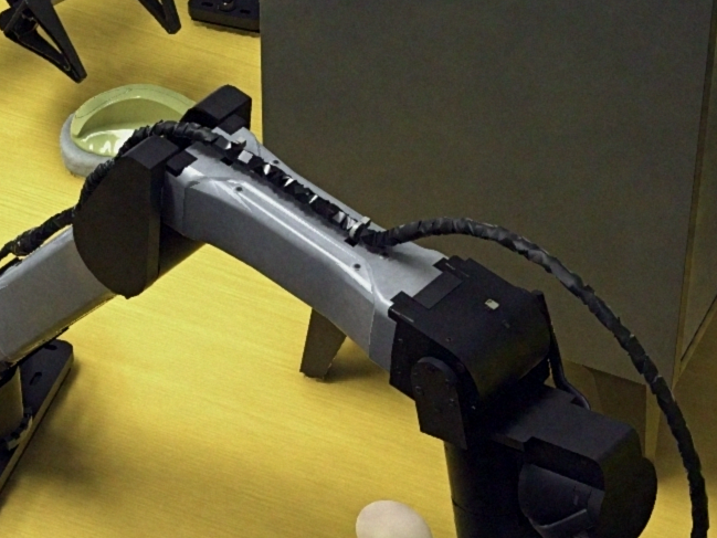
### Tell me the distance from the viewpoint to the surface at x=95, y=114. (in meters)
2.29 meters

### How long would a straight line from the surface at x=588, y=77 to the surface at x=249, y=157 be (meters)?
0.26 meters

### I'd like the distance from the camera to the surface at x=588, y=77. (in meters)
1.81 meters

### Could you tell me how far apart the surface at x=95, y=114 and the surface at x=383, y=199 really are (meters)?
0.41 meters

### Estimate the distance between the camera and the surface at x=570, y=74. (in meters)
1.82 meters

### So which is further, the surface at x=249, y=157 or the surface at x=383, y=199?
the surface at x=383, y=199

### What distance is there between the surface at x=454, y=17 and the surface at x=570, y=74 (meters)?
0.08 meters

### camera to the surface at x=671, y=98 distance pls
(in meters)
1.80 meters

